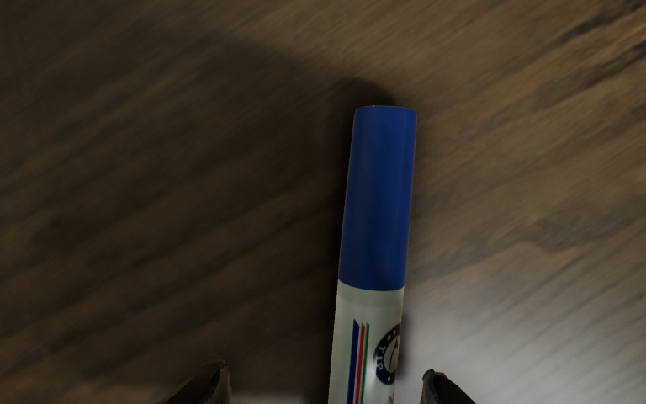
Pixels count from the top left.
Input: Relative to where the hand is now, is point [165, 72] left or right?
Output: left
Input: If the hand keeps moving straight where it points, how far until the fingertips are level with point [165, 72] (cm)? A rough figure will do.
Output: 3 cm
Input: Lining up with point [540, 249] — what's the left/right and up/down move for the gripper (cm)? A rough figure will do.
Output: right: 5 cm and up: 3 cm
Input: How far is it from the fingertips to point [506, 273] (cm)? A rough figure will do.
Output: 5 cm
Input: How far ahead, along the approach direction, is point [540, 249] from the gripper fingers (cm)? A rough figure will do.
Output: 2 cm
